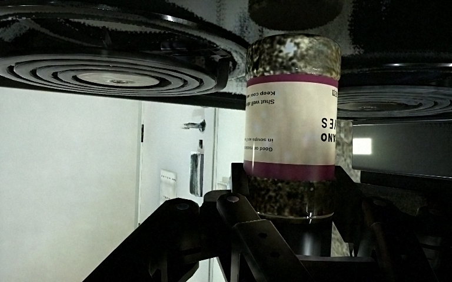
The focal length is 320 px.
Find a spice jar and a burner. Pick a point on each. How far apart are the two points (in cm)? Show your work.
Spice jar: at (283, 144), depth ≈ 13.7 cm
Burner: at (77, 70), depth ≈ 18.7 cm
Gap across the image ≈ 11.9 cm
Depth gap = 18.7 - 13.7 = 5.0 cm
Total distance = √(gap across the image² + depth gap²) = √(11.9² + 5.0²) = 12.9 cm
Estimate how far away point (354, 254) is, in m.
0.129
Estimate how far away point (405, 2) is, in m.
0.122
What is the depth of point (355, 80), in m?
0.382
